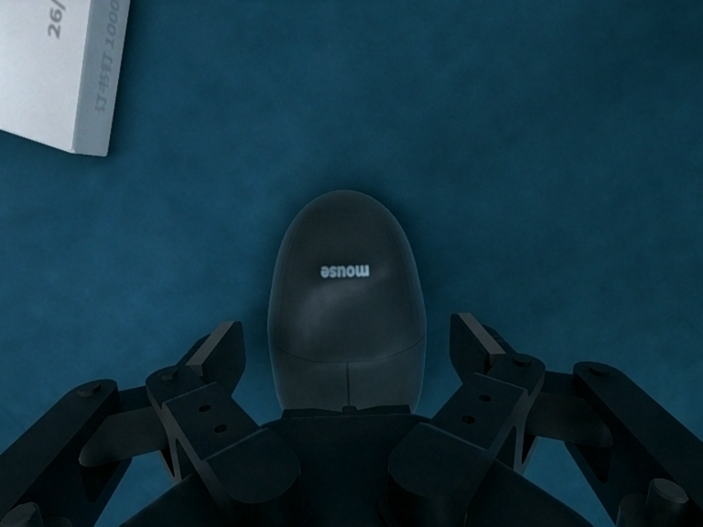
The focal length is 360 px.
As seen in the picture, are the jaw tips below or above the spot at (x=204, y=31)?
below
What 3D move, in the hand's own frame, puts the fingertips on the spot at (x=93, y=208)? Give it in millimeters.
left: 109, up: 52 and forward: 15
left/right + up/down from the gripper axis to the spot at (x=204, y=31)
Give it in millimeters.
left: 55 and up: 120
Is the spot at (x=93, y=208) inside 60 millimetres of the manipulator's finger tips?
no
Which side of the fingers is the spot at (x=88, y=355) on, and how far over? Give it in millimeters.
left: 122
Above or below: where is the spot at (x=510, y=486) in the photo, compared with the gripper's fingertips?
below
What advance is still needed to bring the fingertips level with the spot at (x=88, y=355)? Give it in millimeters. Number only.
14
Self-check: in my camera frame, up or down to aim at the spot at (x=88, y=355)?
down
